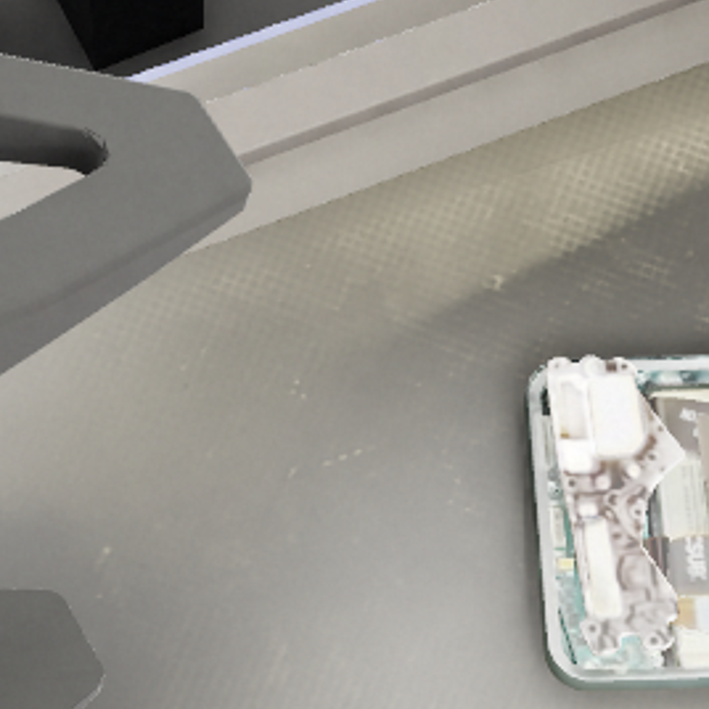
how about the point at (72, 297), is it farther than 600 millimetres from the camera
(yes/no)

no

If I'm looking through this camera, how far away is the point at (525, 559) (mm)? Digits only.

573

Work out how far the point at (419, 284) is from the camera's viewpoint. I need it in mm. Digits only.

597

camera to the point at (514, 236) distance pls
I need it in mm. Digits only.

603

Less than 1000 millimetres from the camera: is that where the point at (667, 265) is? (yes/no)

yes

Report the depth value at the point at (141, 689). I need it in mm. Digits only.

557

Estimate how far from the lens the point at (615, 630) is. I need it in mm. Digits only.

556

